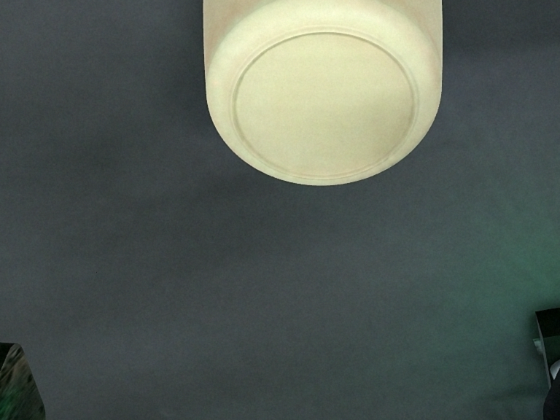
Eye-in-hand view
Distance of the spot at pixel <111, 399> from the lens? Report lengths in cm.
Roughly 45cm from the viewpoint.

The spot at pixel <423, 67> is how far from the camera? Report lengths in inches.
Looks like 6in.

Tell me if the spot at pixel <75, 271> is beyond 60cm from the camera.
no

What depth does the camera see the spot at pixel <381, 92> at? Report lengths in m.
0.15m.

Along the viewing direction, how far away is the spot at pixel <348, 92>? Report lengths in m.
The spot at pixel <348, 92> sits about 0.15m away.

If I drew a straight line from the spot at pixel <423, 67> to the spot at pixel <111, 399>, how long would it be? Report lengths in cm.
38cm

